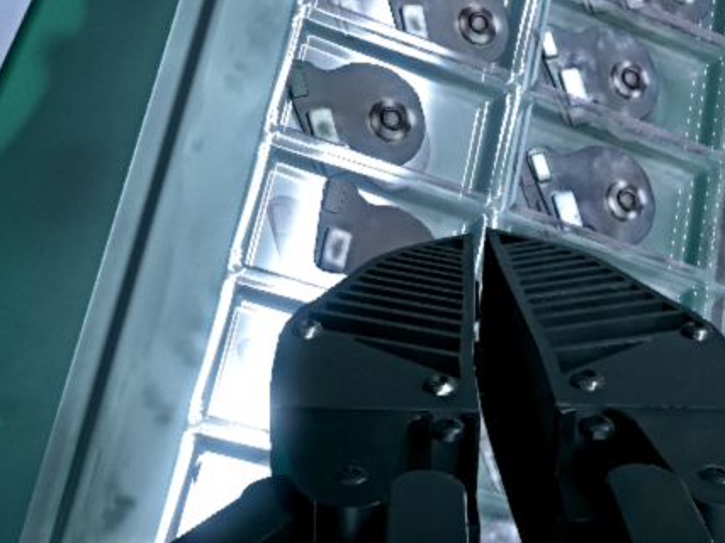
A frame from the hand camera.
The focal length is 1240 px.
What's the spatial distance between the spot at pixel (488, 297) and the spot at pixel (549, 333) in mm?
34 mm
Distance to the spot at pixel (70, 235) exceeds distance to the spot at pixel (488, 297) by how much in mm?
33 mm
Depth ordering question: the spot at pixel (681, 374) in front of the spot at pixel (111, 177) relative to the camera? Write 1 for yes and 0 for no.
1
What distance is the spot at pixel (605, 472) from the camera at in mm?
130 mm
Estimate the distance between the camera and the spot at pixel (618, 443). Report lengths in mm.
128 mm
